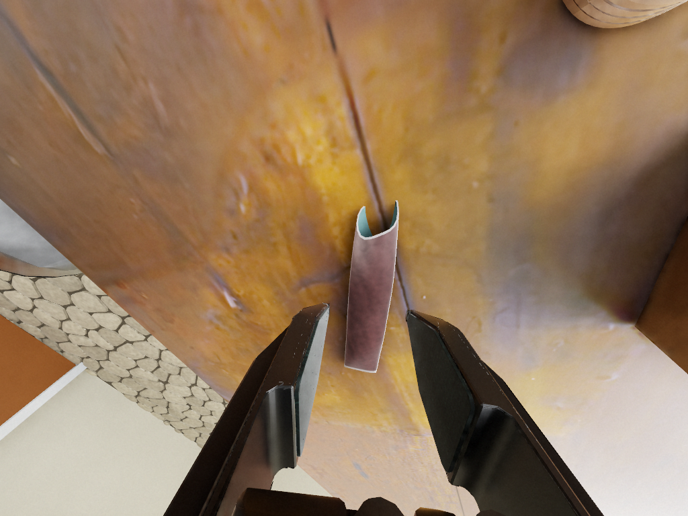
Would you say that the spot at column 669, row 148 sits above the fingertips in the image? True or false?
true
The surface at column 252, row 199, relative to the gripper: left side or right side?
left
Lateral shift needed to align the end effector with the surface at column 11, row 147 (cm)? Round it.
15 cm to the left
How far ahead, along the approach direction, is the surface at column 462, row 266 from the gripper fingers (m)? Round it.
0.01 m
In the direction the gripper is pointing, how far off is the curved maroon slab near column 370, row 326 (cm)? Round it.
1 cm
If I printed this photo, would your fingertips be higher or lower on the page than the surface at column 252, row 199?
lower
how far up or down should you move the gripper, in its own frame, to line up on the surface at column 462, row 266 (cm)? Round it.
2 cm up
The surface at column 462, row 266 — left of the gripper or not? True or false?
false
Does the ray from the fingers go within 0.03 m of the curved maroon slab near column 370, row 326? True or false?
true
